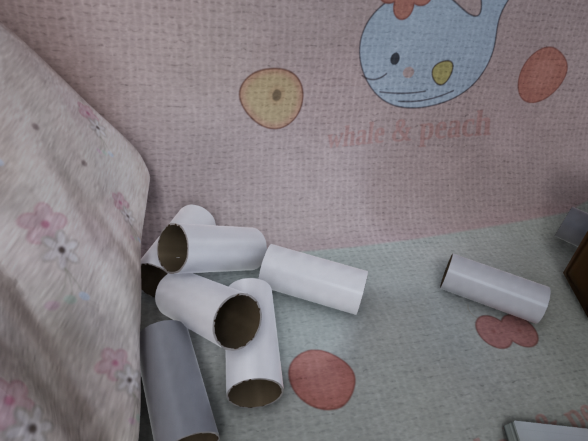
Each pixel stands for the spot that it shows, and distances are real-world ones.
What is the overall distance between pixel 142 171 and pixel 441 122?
361 millimetres

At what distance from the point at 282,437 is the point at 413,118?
39.0cm

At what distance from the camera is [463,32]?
0.535 meters

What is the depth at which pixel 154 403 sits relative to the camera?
0.322 meters

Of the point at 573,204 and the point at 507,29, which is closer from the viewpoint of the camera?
the point at 507,29

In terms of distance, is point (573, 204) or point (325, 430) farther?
point (573, 204)

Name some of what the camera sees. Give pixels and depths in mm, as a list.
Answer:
- white tube (182, 293): 372 mm

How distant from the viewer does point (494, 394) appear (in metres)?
0.404

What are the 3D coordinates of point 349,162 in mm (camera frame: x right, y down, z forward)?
(66, -68, 552)

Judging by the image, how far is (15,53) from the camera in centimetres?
35.6

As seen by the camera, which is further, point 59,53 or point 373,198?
point 373,198

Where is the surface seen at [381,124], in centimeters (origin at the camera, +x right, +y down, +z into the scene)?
(10.4, -11.4, 55.4)

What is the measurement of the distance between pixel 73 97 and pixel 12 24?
0.087m

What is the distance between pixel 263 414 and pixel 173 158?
273 mm

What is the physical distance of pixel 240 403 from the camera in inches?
14.22

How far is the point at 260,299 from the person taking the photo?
0.394 metres

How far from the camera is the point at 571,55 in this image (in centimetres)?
58.4

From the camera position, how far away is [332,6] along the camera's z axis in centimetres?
47.4
